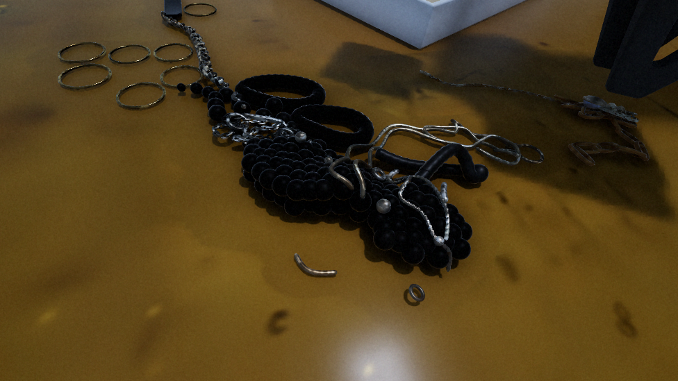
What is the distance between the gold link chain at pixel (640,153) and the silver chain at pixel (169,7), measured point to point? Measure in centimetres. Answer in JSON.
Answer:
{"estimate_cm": 25.8}
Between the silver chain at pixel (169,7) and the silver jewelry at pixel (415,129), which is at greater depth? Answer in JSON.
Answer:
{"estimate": "silver chain"}
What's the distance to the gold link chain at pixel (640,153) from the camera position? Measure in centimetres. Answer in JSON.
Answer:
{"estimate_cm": 12.6}
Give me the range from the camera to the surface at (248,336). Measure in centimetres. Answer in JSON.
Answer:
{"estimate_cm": 7.2}
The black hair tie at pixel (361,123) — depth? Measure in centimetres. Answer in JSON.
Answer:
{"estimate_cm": 11.9}
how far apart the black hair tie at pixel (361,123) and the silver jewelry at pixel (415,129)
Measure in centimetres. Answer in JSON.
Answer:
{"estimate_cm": 2.5}
